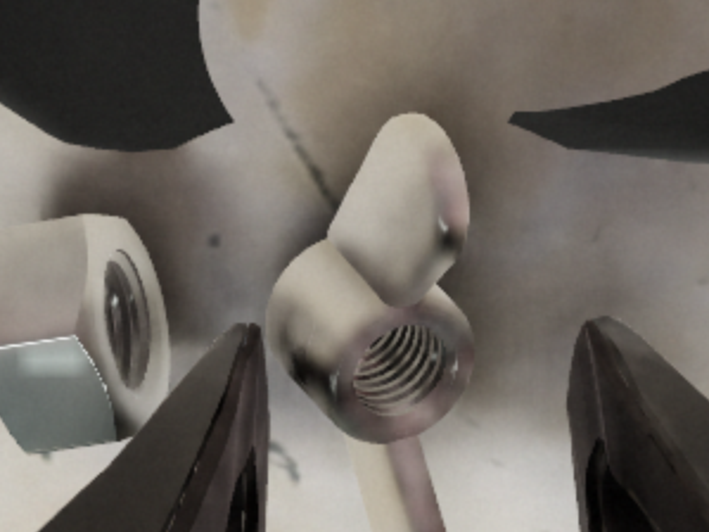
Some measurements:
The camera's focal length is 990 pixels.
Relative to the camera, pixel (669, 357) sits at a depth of 0.123 metres.
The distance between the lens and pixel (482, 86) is 0.106 metres.
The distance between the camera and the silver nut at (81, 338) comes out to 0.096 metres.
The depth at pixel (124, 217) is 0.115 metres.
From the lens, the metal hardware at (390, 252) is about 0.094 metres away.
